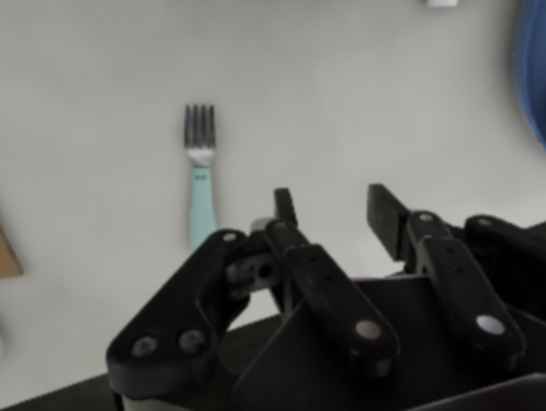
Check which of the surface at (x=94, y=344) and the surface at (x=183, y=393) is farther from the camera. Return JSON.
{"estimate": "surface at (x=94, y=344)"}
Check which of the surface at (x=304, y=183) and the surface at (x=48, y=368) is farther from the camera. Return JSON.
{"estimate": "surface at (x=48, y=368)"}
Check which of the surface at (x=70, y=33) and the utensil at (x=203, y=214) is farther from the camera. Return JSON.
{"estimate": "utensil at (x=203, y=214)"}
